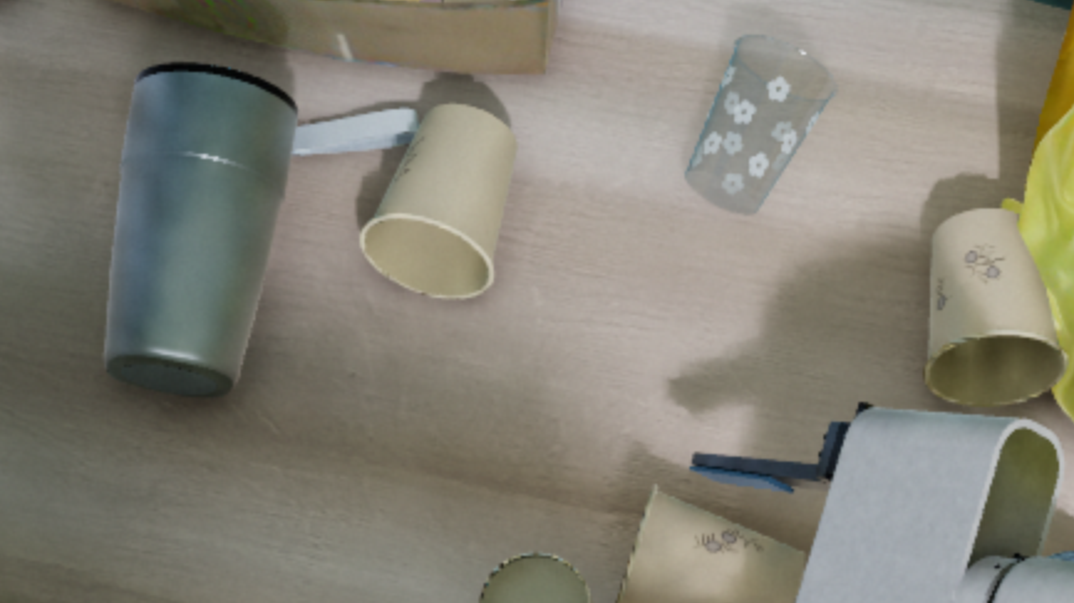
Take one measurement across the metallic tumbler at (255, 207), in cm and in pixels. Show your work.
Physical size ≈ 16.5 cm
Edges: (218, 396), (280, 86)
Size in the image = √((280 − 218)² + (396 − 86)²) = 316 px
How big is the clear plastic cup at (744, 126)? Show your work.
Physical size ≈ 9.4 cm
Edges: (699, 195), (798, 48)
Size in the image = √((798 − 699)² + (195 − 48)²) = 177 px
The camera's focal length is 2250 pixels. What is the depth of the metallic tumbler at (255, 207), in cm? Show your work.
Depth = focal length × physical size / size in the image = 2250 × 16.5 / 316 = 117.5 cm
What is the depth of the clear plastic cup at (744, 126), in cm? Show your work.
Depth = focal length × physical size / size in the image = 2250 × 9.4 / 177 = 119.5 cm
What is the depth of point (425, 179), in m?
1.166
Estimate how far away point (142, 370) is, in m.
1.154
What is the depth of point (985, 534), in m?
0.934
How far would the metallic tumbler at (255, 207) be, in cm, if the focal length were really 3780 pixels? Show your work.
Depth = focal length × physical size / size in the image = 3780 × 16.5 / 316 = 197.4 cm
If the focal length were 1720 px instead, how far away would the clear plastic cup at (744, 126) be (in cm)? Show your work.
Depth = focal length × physical size / size in the image = 1720 × 9.4 / 177 = 91.3 cm
